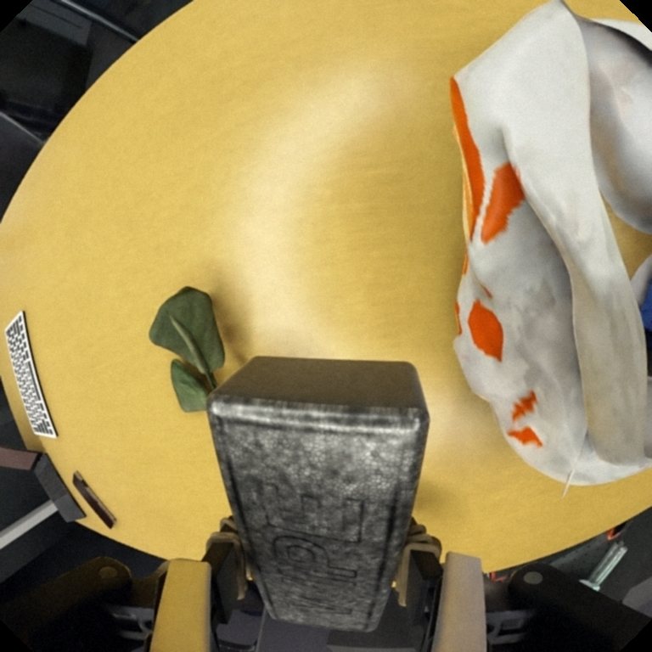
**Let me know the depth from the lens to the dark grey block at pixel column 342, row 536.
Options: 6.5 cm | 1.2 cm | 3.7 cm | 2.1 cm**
6.5 cm

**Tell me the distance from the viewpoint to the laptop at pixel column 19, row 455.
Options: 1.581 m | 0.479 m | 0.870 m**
0.479 m

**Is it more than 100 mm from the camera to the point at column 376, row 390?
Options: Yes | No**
No

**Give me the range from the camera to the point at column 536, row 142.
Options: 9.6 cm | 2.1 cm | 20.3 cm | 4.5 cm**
9.6 cm

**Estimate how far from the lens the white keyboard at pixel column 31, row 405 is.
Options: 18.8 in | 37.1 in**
18.8 in

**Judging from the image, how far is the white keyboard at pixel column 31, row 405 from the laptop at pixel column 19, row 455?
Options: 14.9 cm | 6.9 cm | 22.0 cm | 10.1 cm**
22.0 cm

